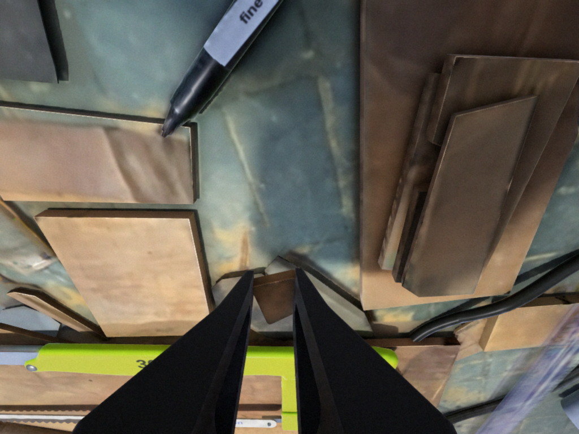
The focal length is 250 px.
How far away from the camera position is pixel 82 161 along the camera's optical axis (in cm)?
12.0

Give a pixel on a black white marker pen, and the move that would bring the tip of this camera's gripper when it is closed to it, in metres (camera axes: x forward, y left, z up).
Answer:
(224,57), offset (-0.022, 0.017, 0.087)

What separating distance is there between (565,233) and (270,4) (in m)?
0.196

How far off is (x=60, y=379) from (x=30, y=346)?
0.049m

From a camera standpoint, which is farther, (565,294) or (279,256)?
(565,294)

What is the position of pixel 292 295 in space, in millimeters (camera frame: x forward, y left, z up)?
(113, -1, -35)

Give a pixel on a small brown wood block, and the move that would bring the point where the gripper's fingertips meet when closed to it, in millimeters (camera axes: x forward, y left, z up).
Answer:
(124, 160), offset (4, 71, 55)

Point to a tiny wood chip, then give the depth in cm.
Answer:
(279,291), 11.2 cm

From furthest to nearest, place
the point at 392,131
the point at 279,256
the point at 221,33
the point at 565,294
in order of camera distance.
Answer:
the point at 565,294 → the point at 279,256 → the point at 392,131 → the point at 221,33

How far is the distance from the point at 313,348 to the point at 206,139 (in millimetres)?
101

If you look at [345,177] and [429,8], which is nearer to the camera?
[429,8]

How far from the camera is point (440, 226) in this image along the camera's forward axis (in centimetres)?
11.4

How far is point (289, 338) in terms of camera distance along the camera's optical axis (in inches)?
7.40

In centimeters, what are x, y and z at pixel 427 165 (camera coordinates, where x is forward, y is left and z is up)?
(11.3, -6.1, 2.3)

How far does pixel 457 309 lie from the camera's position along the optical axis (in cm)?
18.1

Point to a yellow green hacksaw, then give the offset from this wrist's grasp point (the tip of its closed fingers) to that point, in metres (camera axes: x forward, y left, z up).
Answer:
[93,358], offset (0.057, 0.126, -0.067)

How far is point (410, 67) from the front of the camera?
100 millimetres

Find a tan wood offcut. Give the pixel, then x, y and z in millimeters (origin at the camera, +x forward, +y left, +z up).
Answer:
(124, 281), at (155, 100, -39)

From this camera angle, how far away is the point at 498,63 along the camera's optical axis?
8.8 cm

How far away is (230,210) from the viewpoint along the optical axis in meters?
0.140

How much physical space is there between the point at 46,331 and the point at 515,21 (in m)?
0.319

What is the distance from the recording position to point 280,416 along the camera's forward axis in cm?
21.6
